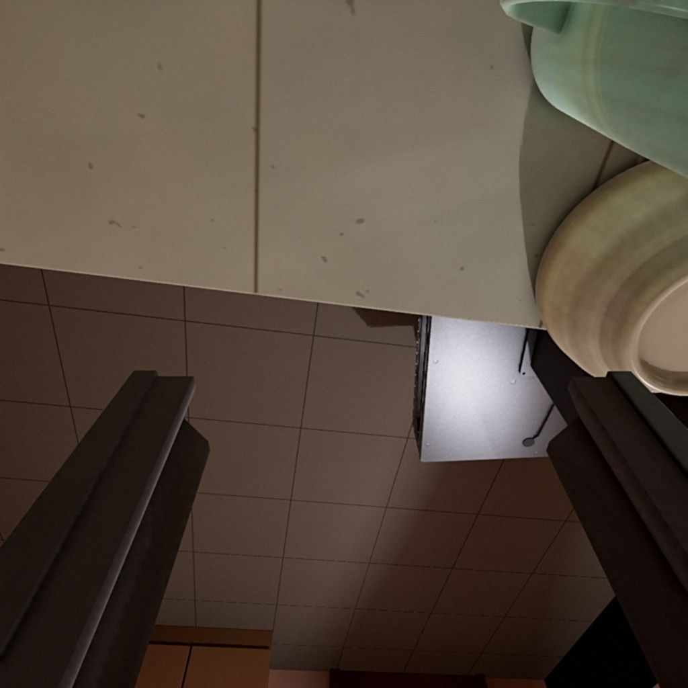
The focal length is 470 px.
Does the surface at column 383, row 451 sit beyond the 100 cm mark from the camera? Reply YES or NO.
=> YES
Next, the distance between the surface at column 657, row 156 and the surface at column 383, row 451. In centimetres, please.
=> 160
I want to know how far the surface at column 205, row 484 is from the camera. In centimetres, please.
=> 179
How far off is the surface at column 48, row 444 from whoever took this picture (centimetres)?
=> 166
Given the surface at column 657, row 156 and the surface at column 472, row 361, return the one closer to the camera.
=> surface at column 657, row 156
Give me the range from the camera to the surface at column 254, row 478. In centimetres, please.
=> 178
